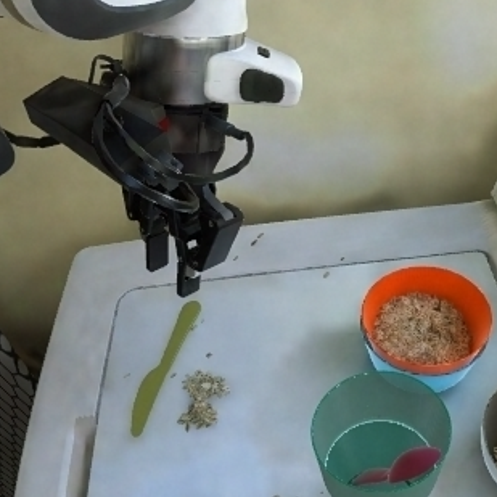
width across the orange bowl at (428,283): 0.118 m.
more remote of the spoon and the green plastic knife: The green plastic knife.
